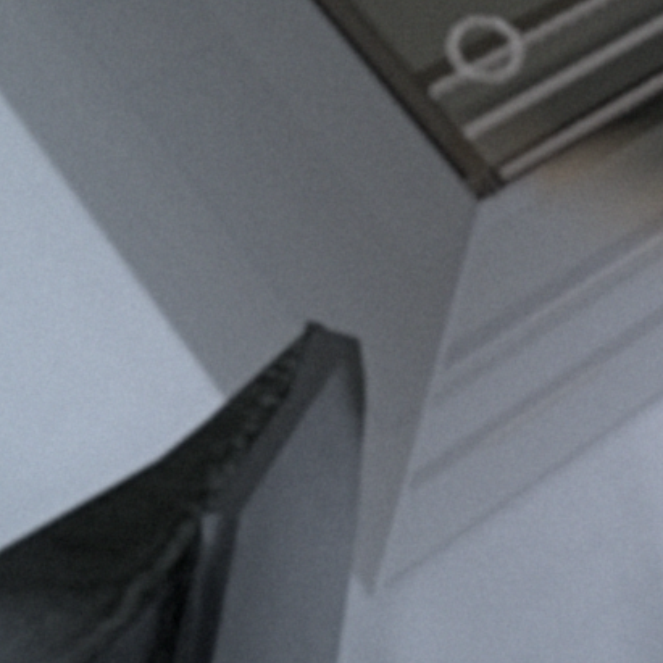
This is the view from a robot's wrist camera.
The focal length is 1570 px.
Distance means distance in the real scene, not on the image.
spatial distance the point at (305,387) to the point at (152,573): 1.4 in
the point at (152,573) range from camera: 3.7 in
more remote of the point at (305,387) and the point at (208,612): The point at (305,387)
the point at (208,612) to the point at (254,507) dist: 0.3 in
